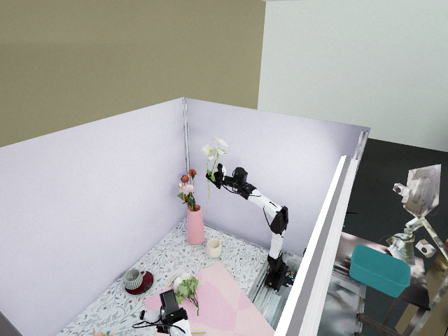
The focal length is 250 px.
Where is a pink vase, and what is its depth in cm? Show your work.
Location: (194, 222)
Opposite edges: (196, 204), (196, 244)
Size in pixels = 244 - 204 = 40 px
Real size ≈ 28.0 cm
Distance from the camera = focal length * real size / size in pixels = 250 * 28.0 / 40 = 175.0 cm
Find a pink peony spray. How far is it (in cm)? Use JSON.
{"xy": [184, 192], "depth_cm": 159.6}
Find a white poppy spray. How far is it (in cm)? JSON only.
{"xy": [206, 148], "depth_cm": 137.1}
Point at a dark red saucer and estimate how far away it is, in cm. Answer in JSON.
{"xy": [148, 281], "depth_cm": 147.2}
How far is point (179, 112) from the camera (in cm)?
160.0
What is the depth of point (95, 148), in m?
1.148
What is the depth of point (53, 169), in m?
1.008
